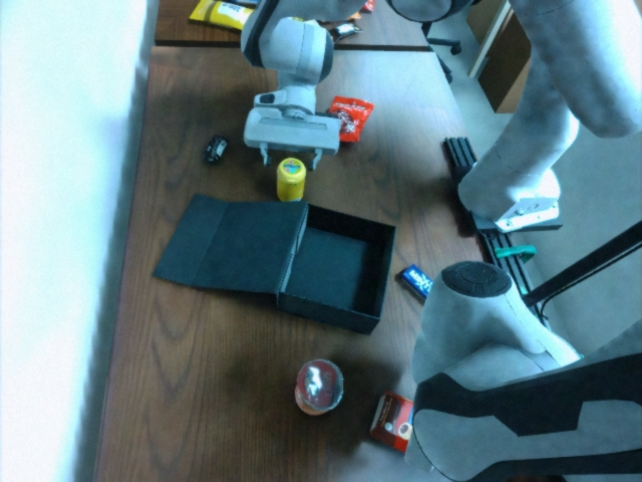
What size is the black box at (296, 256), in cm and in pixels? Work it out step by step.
Physical size ≈ 43.3 cm
Edge pixels: (178, 224), (388, 282)
Size in pixels = sqrt((388 - 178)^2 + (282 - 224)^2) = 218 px
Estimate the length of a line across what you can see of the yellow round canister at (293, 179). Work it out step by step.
Physical size ≈ 5.4 cm
Edge pixels: (278, 179), (304, 179)
Size in pixels = 304 - 278 = 26 px
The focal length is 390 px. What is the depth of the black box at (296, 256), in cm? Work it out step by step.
Distance = focal length * physical size / size in pixels = 390 * 43.3 / 218 = 77.5 cm
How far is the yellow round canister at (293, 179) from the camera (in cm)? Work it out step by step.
Distance = focal length * physical size / size in pixels = 390 * 5.4 / 26 = 81.0 cm
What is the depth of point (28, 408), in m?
0.540
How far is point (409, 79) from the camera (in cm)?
111.4
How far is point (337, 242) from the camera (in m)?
0.813
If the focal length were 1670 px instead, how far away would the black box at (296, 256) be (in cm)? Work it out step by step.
Distance = focal length * physical size / size in pixels = 1670 * 43.3 / 218 = 331.7 cm
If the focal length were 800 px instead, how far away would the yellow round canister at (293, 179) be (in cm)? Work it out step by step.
Distance = focal length * physical size / size in pixels = 800 * 5.4 / 26 = 166.2 cm
